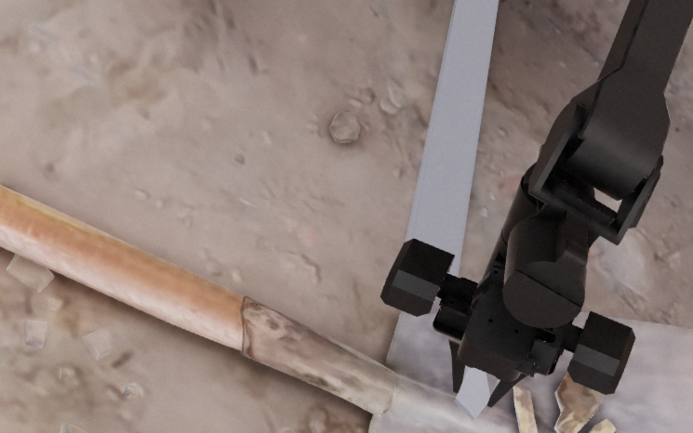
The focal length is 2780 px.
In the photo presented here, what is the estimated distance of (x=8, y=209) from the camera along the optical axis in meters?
2.028

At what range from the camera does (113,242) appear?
2059 millimetres

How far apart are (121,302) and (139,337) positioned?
0.099 ft

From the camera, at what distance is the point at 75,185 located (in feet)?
6.920

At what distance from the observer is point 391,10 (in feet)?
7.679

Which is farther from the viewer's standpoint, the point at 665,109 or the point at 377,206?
the point at 377,206

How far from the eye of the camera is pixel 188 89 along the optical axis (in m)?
2.201

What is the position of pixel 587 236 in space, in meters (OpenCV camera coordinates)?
(0.168, 0.014, 1.932)

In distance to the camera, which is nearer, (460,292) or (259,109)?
(460,292)

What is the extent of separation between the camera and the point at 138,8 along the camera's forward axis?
221.2 centimetres

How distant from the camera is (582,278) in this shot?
191.7cm

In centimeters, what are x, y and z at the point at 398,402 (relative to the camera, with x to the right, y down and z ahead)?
(4.0, 14.3, 213.2)

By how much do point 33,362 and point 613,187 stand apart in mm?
441

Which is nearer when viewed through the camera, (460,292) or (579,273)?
(579,273)

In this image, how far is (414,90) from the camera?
231.4cm

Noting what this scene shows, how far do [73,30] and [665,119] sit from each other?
492 mm

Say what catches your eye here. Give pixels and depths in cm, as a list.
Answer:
- small tan strip (524, 426): 214.4 cm
- long blue-grey strip (443, 224): 225.8 cm

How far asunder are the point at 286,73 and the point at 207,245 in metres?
0.188
